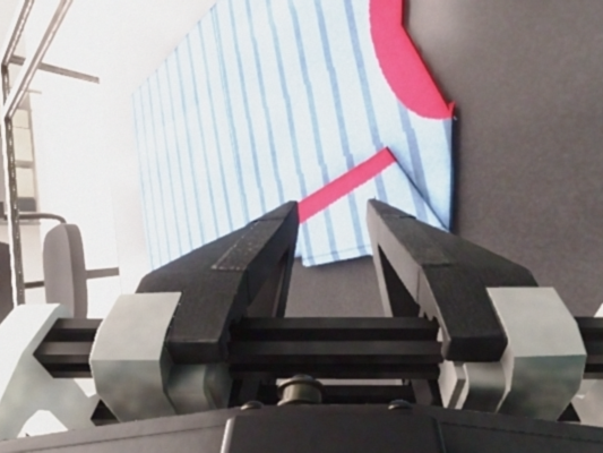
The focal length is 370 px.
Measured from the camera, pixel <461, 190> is 22.8 cm away.
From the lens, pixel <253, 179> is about 36.1 cm away.
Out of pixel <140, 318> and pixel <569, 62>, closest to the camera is pixel <140, 318>.
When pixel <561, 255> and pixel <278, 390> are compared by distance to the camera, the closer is pixel <278, 390>.
